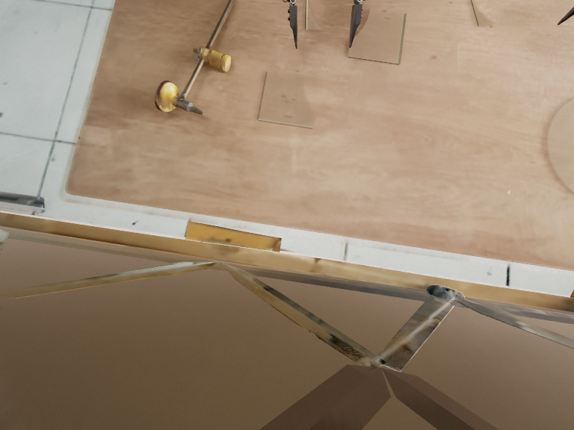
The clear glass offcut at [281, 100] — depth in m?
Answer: 0.507 m.
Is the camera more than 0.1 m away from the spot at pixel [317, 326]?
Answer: Yes.
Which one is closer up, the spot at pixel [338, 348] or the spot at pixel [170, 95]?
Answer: The spot at pixel [338, 348].
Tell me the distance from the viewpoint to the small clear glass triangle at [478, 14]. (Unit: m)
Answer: 0.527 m.
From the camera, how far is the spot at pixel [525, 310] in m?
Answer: 0.341 m.
